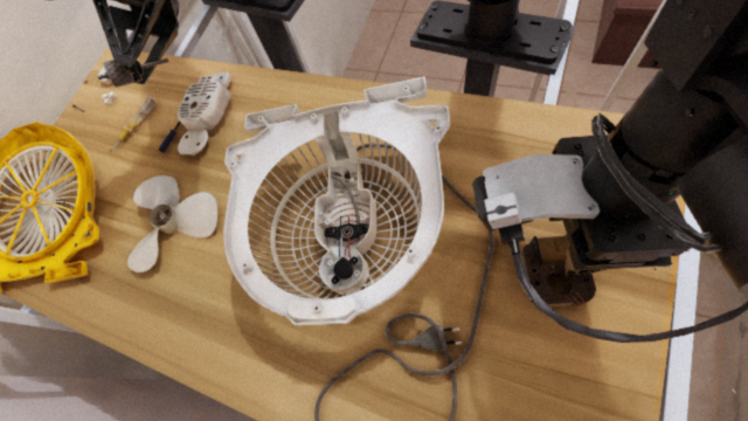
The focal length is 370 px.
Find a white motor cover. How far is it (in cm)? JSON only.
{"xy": [212, 110], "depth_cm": 55.9}
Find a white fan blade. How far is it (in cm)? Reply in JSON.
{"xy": [188, 220], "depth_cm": 52.1}
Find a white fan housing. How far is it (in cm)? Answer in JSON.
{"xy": [262, 152], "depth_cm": 44.8}
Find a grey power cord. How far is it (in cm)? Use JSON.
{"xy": [430, 338], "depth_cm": 38.7}
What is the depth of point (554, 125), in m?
0.46
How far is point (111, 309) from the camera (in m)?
0.51
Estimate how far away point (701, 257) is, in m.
1.19
